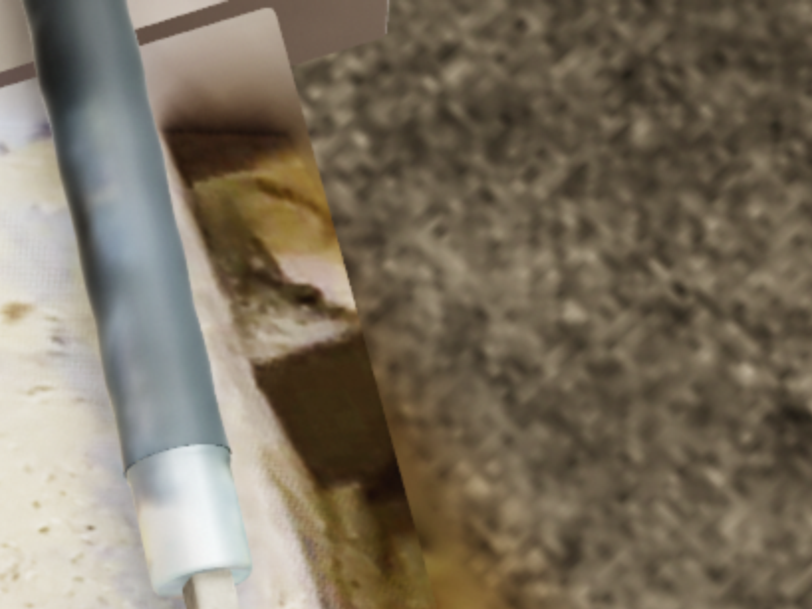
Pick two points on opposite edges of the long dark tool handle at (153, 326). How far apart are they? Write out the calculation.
Actual size ≈ 3.8 cm
Edges: (97, 339), (198, 317)
Size in the image = sqrt((198 - 97)^2 + (339 - 317)^2) = 103 px
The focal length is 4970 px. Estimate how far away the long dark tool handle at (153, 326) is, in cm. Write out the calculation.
Distance from the camera = focal length * actual size / size in the image = 4970 * 3.8 / 103 = 183.4 cm
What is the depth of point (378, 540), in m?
1.862
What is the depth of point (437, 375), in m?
2.245
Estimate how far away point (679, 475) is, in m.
2.235
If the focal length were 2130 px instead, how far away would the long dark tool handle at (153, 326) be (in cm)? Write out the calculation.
Distance from the camera = focal length * actual size / size in the image = 2130 * 3.8 / 103 = 78.6 cm
